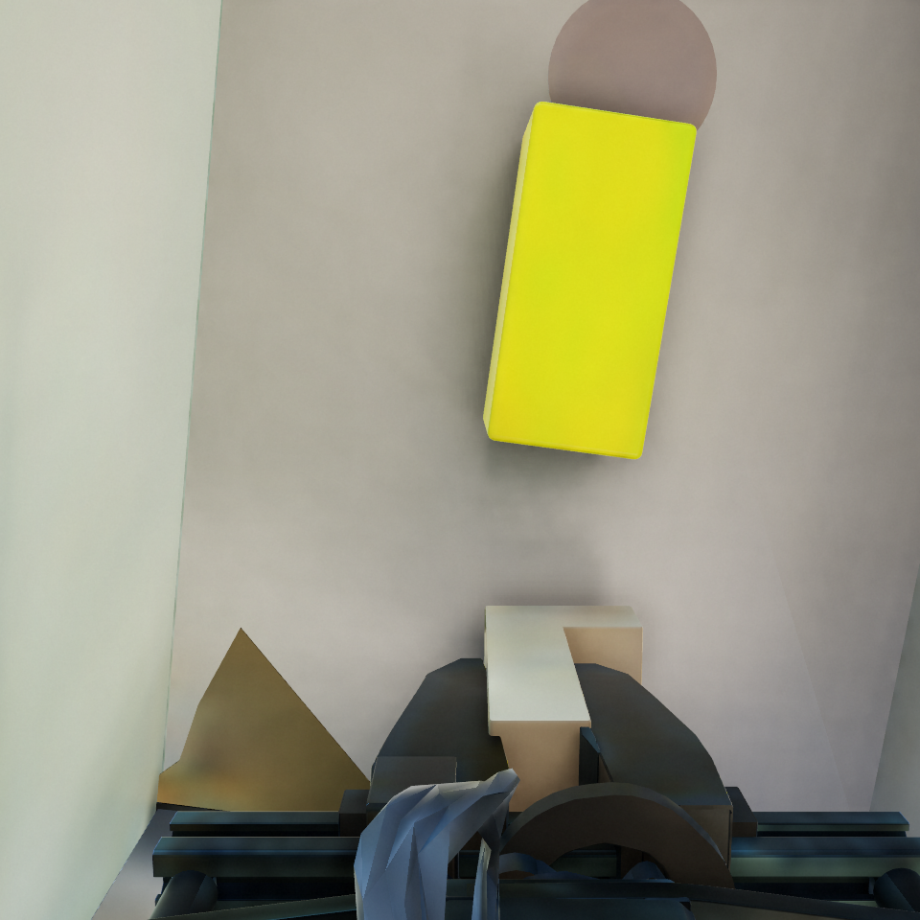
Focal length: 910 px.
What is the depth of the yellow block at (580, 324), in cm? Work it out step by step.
Actual size ≈ 5.9 cm
Edge pixels: (561, 449), (613, 112)
Size in the image = √((613 - 561)² + (449 - 112)²) = 341 px
Distance from the camera = focal length × actual size / size in the image = 910 × 5.9 / 341 = 15.7 cm
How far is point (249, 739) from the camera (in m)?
0.203
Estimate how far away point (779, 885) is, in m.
0.119
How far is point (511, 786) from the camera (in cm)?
6.5
